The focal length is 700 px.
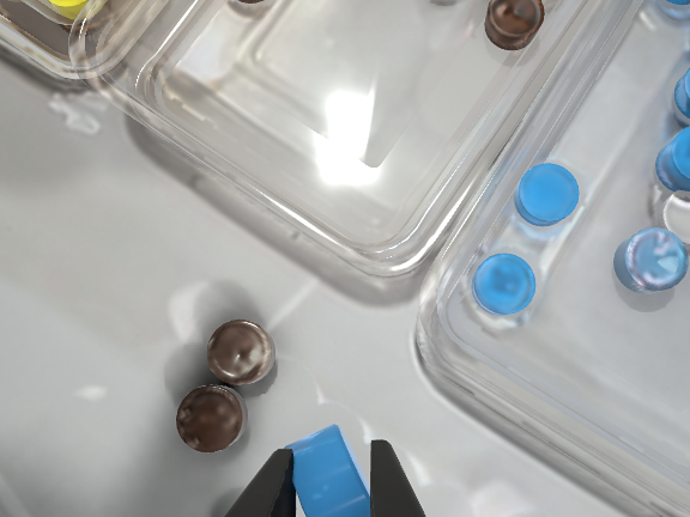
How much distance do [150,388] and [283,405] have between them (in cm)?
4.2

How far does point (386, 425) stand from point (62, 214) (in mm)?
125

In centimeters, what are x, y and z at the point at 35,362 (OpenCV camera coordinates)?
(-9.8, 3.3, 22.5)

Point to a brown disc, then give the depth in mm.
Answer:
(198, 421), 207 mm

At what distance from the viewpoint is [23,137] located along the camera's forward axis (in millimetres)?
238

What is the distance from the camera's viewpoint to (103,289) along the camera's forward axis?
0.747 feet

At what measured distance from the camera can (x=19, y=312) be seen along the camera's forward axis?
227 millimetres

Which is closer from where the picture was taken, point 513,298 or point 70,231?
point 513,298

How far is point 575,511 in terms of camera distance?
0.210 m

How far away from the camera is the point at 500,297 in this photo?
0.210 m

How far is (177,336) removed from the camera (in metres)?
0.224

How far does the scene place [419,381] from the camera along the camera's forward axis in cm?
21.8

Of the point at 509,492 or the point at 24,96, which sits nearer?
the point at 509,492

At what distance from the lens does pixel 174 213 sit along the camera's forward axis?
0.231 meters

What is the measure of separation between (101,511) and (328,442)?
120 mm

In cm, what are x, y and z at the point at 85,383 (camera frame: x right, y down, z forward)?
(-8.1, 3.9, 22.3)
